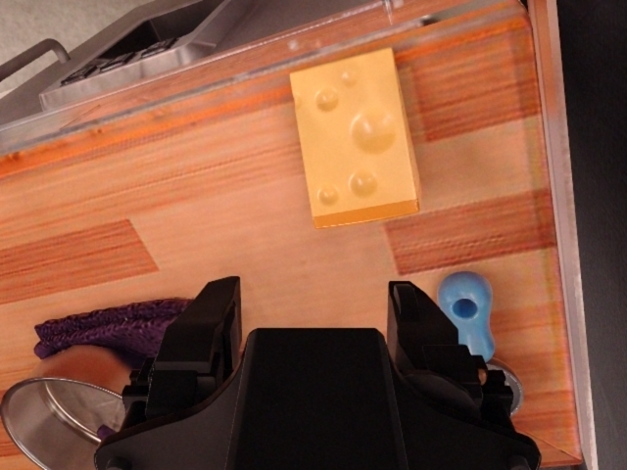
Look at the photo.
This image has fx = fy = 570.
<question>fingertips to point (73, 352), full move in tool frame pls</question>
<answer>Approximately 0.117 m to the left, 0.066 m down and 0.066 m forward.</answer>
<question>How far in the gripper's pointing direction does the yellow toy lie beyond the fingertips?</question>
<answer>The yellow toy is 0.039 m ahead.</answer>
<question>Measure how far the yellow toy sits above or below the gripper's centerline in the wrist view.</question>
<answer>The yellow toy is 0.061 m up.</answer>
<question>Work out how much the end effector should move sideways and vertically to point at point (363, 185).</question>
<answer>You'd go 0.018 m to the right and 0.034 m up.</answer>
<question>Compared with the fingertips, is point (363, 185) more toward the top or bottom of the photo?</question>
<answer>Point (363, 185) is nearer the top of the photo than the fingertips.</answer>
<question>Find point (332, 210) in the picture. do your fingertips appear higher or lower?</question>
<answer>In the picture, the fingertips appear lower than point (332, 210).</answer>
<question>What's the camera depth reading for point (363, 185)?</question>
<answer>Roughly 0.201 m.</answer>
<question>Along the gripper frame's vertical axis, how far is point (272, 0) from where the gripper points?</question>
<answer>0.083 m up in the wrist view.</answer>
